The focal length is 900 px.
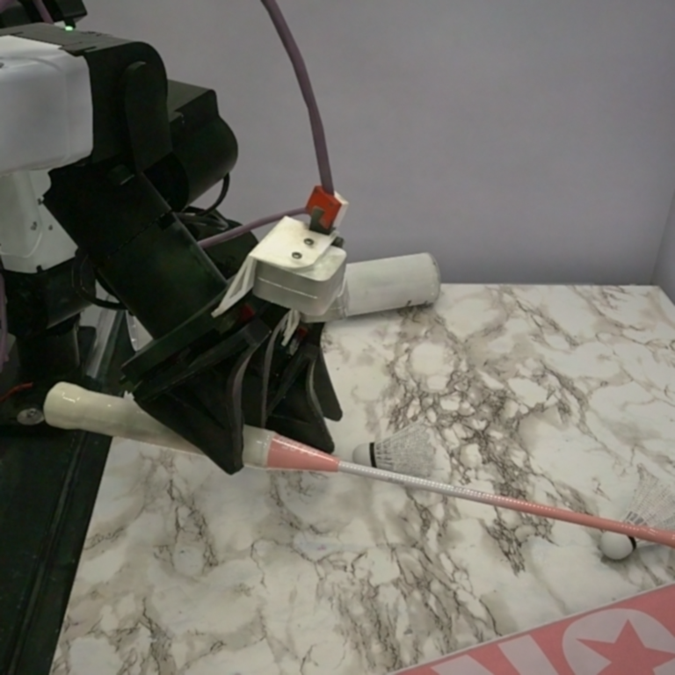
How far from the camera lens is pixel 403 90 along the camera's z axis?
3.819ft

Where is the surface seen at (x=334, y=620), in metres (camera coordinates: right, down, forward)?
(-0.002, 0.229, 0.732)

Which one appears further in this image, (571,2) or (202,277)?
(571,2)

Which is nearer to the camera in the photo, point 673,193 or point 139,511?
point 139,511

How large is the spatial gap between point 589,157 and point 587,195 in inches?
2.13

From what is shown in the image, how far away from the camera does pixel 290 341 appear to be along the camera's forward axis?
0.805m

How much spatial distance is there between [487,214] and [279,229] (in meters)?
0.794

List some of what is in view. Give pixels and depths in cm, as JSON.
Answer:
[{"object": "badminton racket", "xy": [285, 450], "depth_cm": 57.5}, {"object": "white shuttlecock tube", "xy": [403, 277], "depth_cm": 115.0}]

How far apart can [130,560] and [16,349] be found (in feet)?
1.250

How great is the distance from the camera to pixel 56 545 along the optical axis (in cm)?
80.9

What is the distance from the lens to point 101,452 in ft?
3.041

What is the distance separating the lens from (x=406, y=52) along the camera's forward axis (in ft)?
3.744

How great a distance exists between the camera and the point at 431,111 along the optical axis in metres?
1.178

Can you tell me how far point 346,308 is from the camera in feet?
2.583

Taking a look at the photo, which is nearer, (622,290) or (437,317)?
(437,317)

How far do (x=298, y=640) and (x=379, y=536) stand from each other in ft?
0.454

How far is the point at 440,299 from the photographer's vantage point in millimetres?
1218

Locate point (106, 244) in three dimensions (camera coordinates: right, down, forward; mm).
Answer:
(-131, -53, 513)
